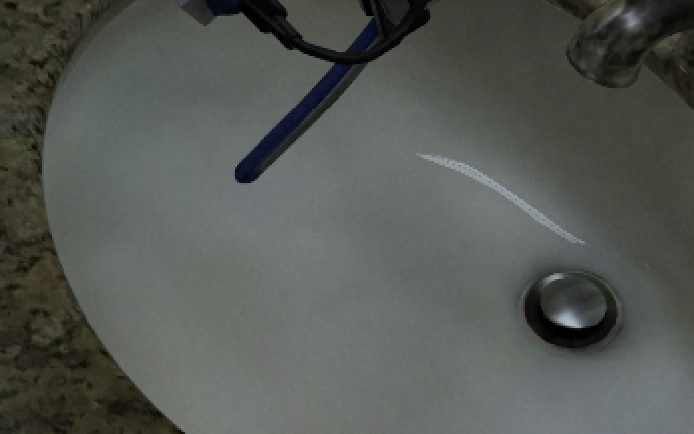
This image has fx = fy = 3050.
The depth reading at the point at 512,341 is 1.65 m.
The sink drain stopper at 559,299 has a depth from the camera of 1.66 m.
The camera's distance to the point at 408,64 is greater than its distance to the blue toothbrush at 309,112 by 0.43 m.
